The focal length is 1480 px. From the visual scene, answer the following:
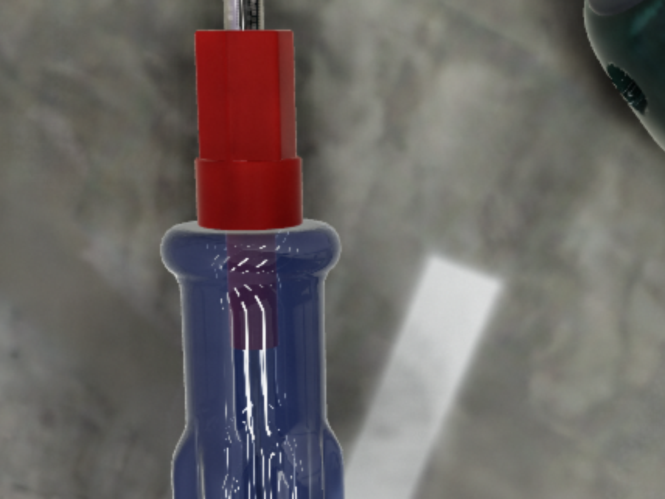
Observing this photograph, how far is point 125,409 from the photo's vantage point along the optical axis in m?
0.185

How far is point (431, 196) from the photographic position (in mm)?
187

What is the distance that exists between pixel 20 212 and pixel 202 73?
0.030 metres

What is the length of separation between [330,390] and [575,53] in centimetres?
5.3

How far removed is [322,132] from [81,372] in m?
0.042

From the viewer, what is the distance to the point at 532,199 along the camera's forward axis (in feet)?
0.620

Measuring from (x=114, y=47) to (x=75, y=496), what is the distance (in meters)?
0.055

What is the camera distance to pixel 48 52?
0.179 meters

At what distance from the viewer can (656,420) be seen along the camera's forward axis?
0.640ft

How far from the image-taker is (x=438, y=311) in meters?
0.189

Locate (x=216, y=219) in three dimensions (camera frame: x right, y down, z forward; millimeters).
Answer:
(-13, -3, 168)

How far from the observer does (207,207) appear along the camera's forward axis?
16.9cm

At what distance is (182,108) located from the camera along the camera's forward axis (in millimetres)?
182

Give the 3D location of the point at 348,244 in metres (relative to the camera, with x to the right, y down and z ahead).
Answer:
(0.002, -0.001, 0.186)

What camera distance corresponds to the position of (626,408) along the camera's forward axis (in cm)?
19.4

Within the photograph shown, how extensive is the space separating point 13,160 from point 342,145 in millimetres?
39

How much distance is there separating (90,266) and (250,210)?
0.026 meters

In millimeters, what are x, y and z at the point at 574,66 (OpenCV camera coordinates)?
(31, -23, 188)
